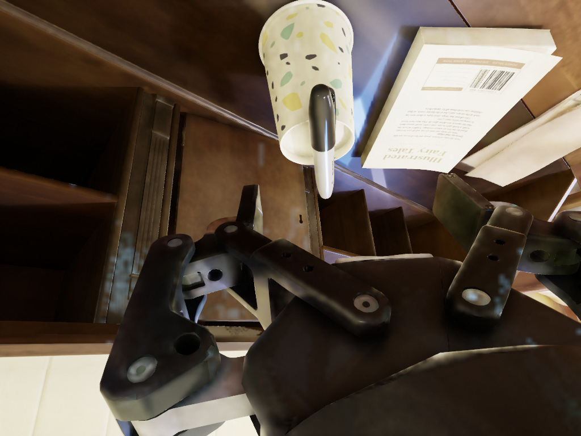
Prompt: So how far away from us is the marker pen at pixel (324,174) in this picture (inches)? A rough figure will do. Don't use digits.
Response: Eleven inches

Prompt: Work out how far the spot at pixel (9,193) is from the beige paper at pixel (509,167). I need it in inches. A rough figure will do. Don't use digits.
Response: Twenty-four inches

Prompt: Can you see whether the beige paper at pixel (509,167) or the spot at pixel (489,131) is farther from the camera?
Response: The beige paper at pixel (509,167)

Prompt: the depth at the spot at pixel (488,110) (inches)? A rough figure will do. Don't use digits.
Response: Fourteen inches

